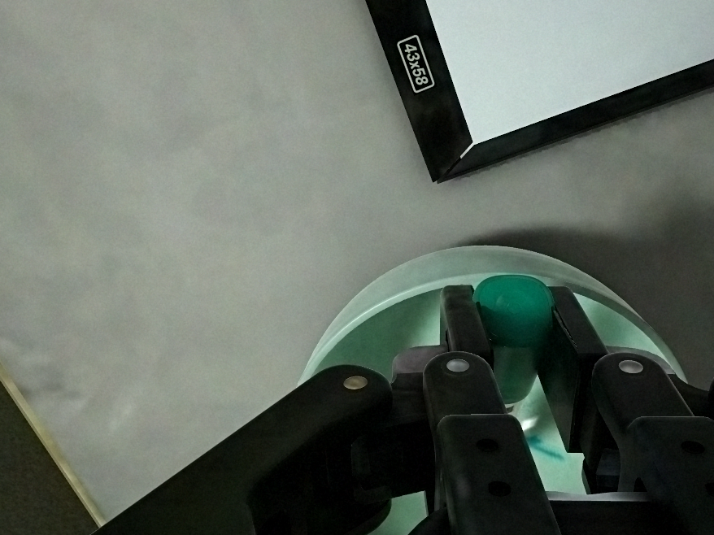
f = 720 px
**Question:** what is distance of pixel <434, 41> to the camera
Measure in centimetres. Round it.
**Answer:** 26 centimeters or so.

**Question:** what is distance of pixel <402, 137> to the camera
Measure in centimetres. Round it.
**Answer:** 29 centimeters or so.

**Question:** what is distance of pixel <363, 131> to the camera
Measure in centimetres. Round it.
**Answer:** 29 centimeters or so.

